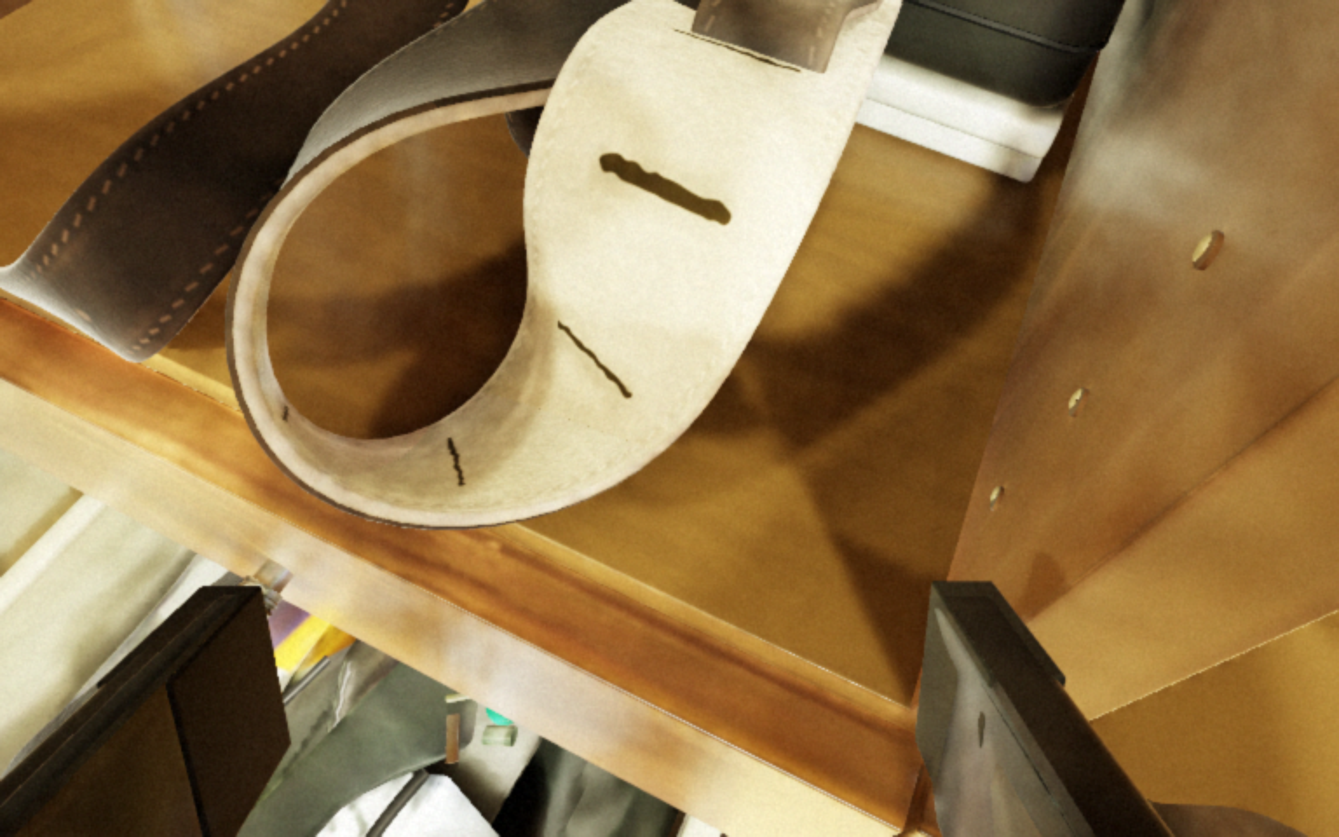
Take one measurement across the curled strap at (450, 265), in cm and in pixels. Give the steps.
True span ≈ 14.5 cm
Edge pixels: (6, 265), (789, 265)
Span in pixels = 789 - 6 = 783 px
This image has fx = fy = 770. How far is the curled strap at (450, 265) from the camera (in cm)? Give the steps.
Distance = focal length × true span / span in pixels = 770 × 14.5 / 783 = 14.3 cm
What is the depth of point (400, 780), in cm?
32.8
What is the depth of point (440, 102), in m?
0.122
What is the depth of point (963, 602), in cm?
8.0
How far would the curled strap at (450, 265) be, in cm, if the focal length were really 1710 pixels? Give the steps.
Distance = focal length × true span / span in pixels = 1710 × 14.5 / 783 = 31.7 cm
